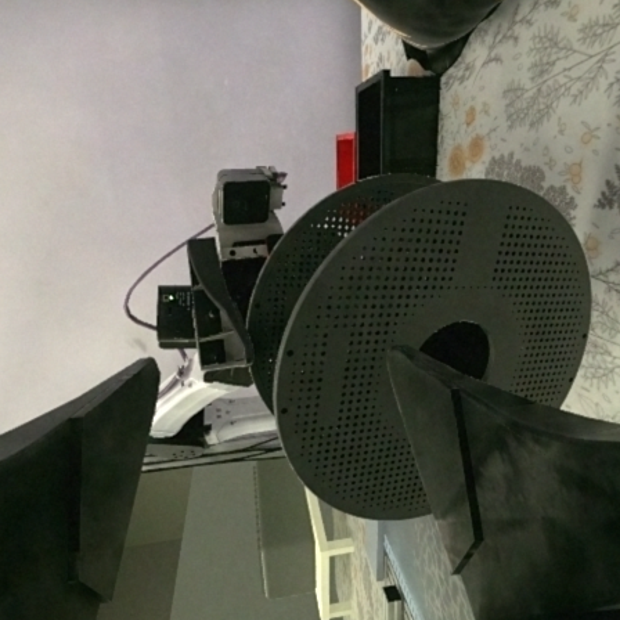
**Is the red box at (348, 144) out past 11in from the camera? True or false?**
True.

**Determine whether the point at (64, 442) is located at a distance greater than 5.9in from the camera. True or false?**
False.

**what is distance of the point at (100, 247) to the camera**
33.3in.

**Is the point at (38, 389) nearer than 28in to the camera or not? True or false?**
False.

